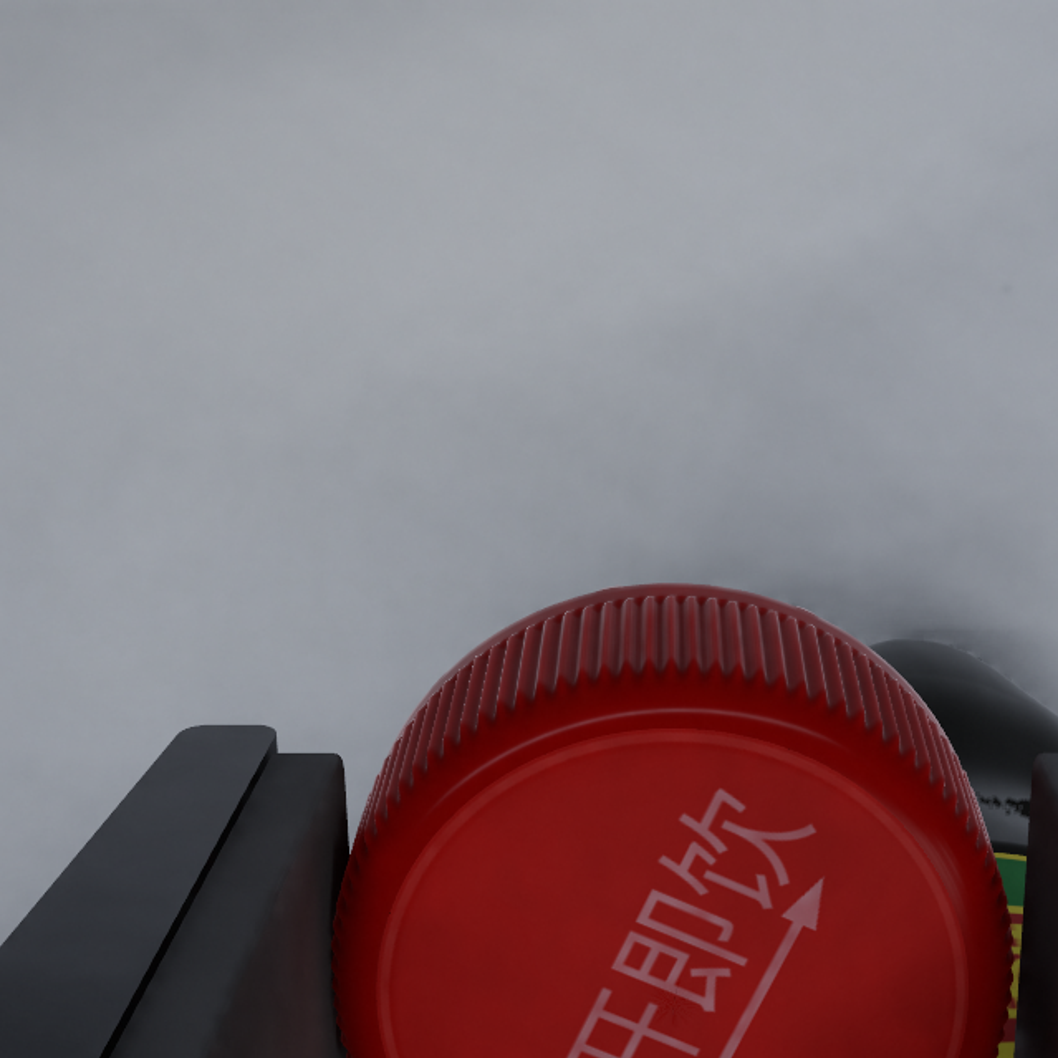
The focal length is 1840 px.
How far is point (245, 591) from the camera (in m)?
0.217
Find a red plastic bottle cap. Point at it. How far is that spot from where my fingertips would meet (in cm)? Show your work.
Where the fingertips would meet: at (687, 920), depth ~ 8.5 cm
Red plastic bottle cap: at (646, 878), depth ~ 7.6 cm
Forward = object depth - fingertip depth = 7.6 - 8.5 = -0.9 cm
Right of the fingertips ~ -0.2 cm
Down from the fingertips ~ -0.3 cm
Straight-line distance = sqrt(forward**2 + right**2 + down**2) = sqrt((-0.9)**2 + (-0.2)**2 + (-0.3)**2) = 1.0 cm
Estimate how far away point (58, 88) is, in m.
0.198
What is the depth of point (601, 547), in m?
0.215
